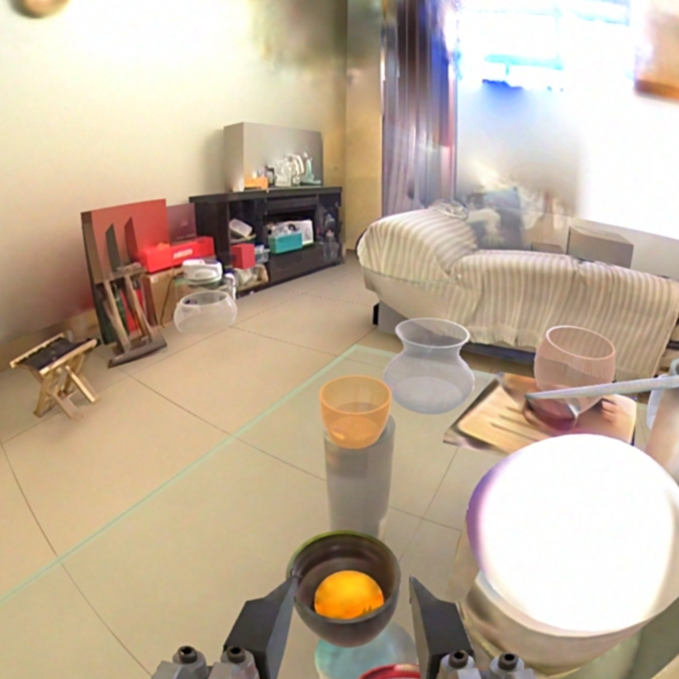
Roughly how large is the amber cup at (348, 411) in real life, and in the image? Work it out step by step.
Physical size ≈ 6.4 cm
Opposite edges: (320, 411), (389, 411)
Size in pixels = 389 - 320 = 69 px
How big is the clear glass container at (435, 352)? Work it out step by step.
Physical size ≈ 9.3 cm
Opposite edges: (385, 366), (468, 366)
Size in pixels = 468 - 385 = 83 px
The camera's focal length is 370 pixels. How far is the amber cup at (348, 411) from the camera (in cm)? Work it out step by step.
Depth = focal length × physical size / size in pixels = 370 × 6.4 / 69 = 34.3 cm
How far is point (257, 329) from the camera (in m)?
1.699
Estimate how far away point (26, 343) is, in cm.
127.8
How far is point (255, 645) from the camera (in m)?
0.073
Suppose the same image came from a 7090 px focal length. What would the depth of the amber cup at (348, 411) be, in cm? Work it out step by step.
Depth = focal length × physical size / size in pixels = 7090 × 6.4 / 69 = 657.6 cm
